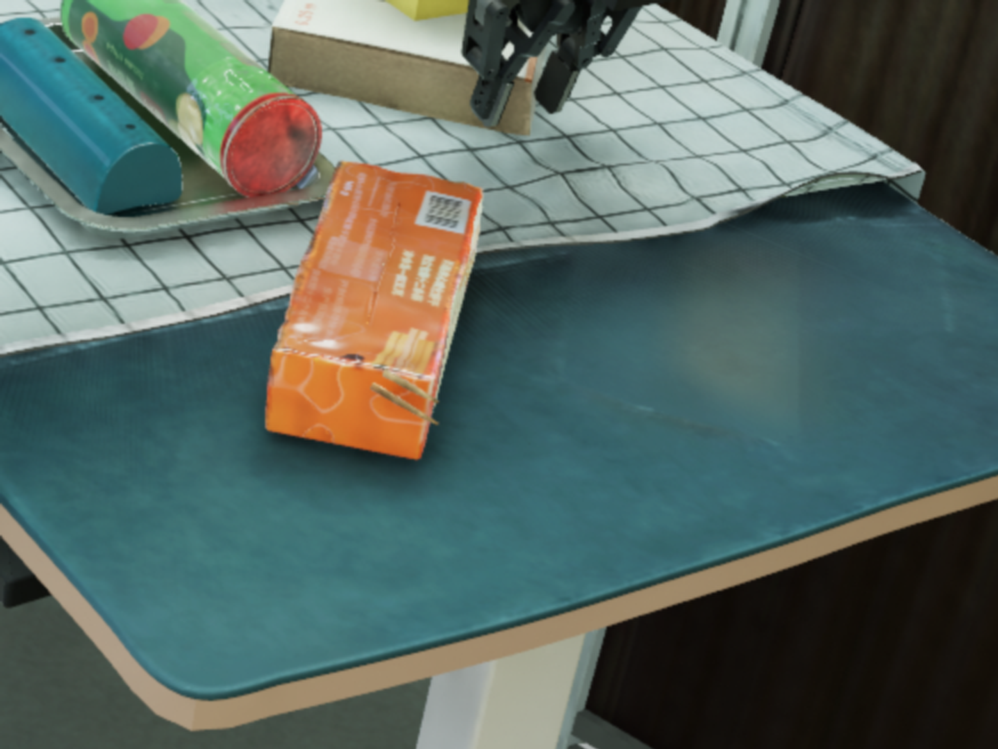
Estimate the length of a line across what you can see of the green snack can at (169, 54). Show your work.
Real size: about 6.5 cm
Endpoints: (134, 97), (202, 16)
Size in the image = sqrt((202 - 134)^2 + (97 - 16)^2) = 106 px
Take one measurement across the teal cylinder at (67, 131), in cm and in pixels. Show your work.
Real size: about 5.8 cm
Endpoints: (41, 159), (110, 89)
Size in the image = sqrt((110 - 41)^2 + (159 - 89)^2) = 98 px
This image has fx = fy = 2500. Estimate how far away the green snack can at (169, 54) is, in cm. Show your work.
Depth = focal length * real size / size in the image = 2500 * 6.5 / 106 = 153.3 cm
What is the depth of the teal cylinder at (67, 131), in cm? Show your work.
Depth = focal length * real size / size in the image = 2500 * 5.8 / 98 = 148.0 cm
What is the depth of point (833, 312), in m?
1.524
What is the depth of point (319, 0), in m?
1.644
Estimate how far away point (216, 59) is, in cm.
148.6
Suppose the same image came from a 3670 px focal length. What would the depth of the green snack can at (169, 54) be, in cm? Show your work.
Depth = focal length * real size / size in the image = 3670 * 6.5 / 106 = 225.0 cm
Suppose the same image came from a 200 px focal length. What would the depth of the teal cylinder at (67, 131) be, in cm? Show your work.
Depth = focal length * real size / size in the image = 200 * 5.8 / 98 = 11.8 cm
